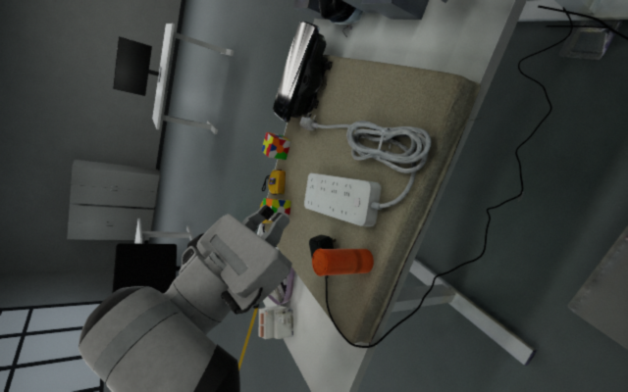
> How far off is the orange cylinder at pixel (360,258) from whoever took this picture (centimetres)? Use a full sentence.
The orange cylinder at pixel (360,258) lies at roughly 59 centimetres from the camera.
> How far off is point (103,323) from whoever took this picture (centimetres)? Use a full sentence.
Point (103,323) lies at roughly 33 centimetres from the camera.
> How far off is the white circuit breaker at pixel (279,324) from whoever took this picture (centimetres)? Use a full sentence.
The white circuit breaker at pixel (279,324) lies at roughly 87 centimetres from the camera.
